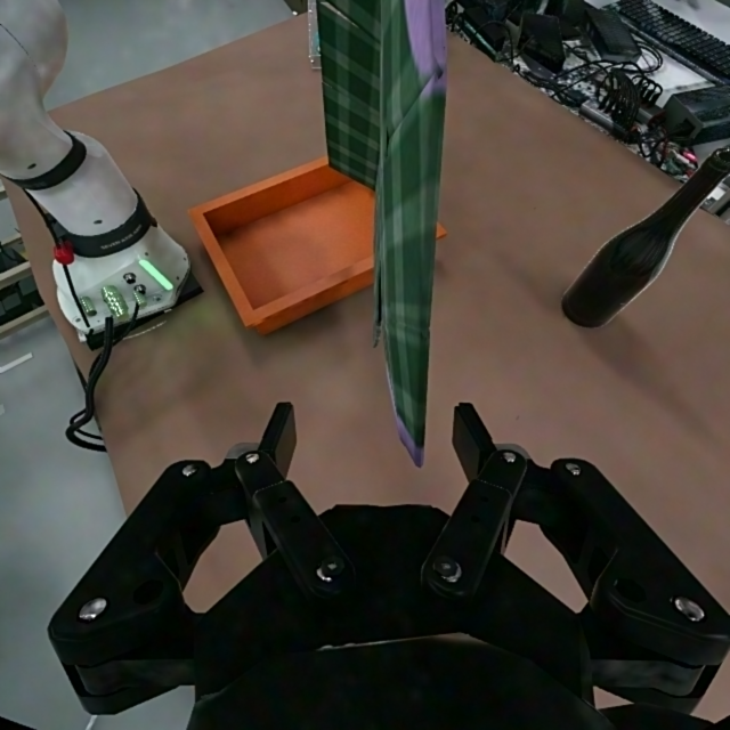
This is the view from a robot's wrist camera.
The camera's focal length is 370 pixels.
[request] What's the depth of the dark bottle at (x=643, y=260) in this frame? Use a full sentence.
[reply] The distance from the camera to the dark bottle at (x=643, y=260) is 50.3 centimetres.
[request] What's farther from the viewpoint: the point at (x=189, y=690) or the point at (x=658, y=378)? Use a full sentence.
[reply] Comparing the point at (x=189, y=690) with the point at (x=658, y=378), the object at greater depth is the point at (x=189, y=690).
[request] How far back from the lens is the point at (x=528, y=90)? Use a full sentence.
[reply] In camera coordinates, the point at (x=528, y=90) has a depth of 93.2 centimetres.
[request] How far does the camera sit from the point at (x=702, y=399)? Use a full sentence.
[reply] The point at (x=702, y=399) appears at a camera distance of 58.9 centimetres.
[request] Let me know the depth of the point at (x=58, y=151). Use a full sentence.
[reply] Relative to the camera, the point at (x=58, y=151) sits at a depth of 42.7 centimetres.
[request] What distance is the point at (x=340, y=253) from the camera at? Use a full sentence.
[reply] The camera is separated from the point at (x=340, y=253) by 71.7 centimetres.
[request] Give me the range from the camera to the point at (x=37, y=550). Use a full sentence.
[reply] The z-distance from the camera to the point at (x=37, y=550) is 116.6 centimetres.
